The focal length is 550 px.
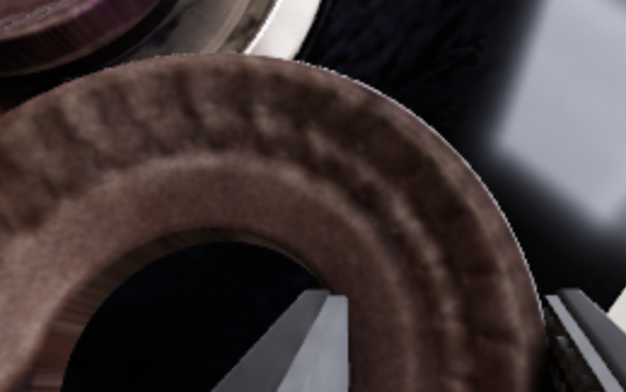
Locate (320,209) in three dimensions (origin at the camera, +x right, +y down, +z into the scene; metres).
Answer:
(0.002, 0.002, 0.106)

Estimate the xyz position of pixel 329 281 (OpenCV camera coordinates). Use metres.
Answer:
(0.004, 0.016, 0.102)

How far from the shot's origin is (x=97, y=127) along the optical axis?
11.6 centimetres

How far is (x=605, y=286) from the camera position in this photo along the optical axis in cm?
15.4

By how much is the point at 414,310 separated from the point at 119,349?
0.11 meters

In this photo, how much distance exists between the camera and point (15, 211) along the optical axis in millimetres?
115

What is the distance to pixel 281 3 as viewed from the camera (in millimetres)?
201

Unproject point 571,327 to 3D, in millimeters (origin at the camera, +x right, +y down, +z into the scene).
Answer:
(37, 19, 74)

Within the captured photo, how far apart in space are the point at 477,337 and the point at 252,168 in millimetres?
53

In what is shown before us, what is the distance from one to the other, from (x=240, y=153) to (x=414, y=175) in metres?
0.04

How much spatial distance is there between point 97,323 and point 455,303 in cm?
12.7

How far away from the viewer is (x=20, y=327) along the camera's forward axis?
0.11 m

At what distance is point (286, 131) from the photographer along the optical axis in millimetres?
109

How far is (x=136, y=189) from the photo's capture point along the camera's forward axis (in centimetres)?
11.4

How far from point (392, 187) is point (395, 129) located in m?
0.01

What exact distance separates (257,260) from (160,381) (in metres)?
0.04

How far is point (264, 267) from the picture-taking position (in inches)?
7.03

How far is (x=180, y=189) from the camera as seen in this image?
0.11m
